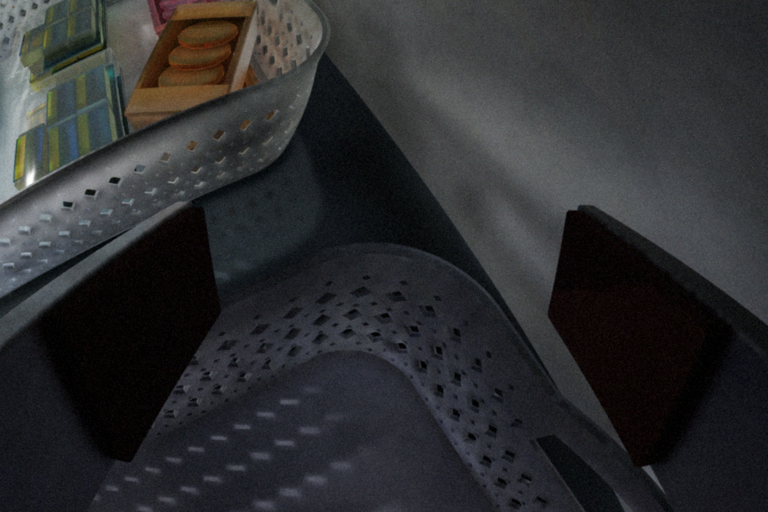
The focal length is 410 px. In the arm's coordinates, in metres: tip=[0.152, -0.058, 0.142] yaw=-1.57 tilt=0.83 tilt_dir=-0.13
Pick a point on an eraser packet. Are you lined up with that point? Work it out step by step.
Eraser packet: at (44, 27)
Spot straight below the gripper: (346, 354)
Gap right in the image ≈ -0.228 m
Gap up in the image ≈ 0.185 m
Image right, in the arm's axes = (cos(yaw), sin(yaw)) = (cos(-1.57), sin(-1.57)) = (0.001, -1.000)
Image up, in the arm's axes = (-sin(yaw), cos(yaw)) = (1.000, 0.001)
Move = gap right × image right + gap up × image up = -0.228 × (0.001, -1.000) + 0.185 × (1.000, 0.001) = (0.185, 0.228) m
New position = tip + move = (0.152, -0.058) + (0.185, 0.228) = (0.337, 0.170) m
Distance to move = √(0.185² + 0.228²) = 0.294 m
Lined up (within 0.02 m)? 0.294 ≥ 0.02, so no
